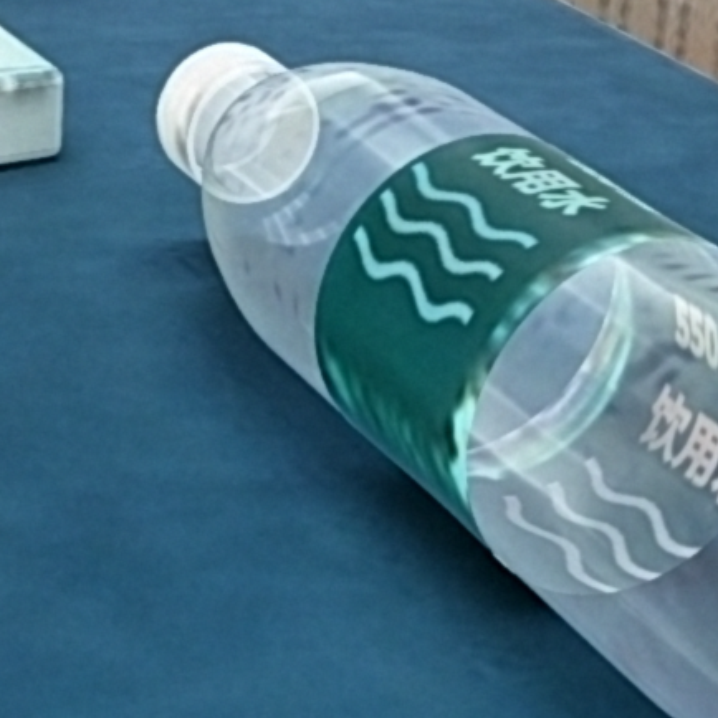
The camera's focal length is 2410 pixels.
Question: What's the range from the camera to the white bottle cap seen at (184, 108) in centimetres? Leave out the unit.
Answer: 52.6

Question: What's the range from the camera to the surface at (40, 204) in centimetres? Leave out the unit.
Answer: 57.4

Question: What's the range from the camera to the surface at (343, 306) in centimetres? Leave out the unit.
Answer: 43.0

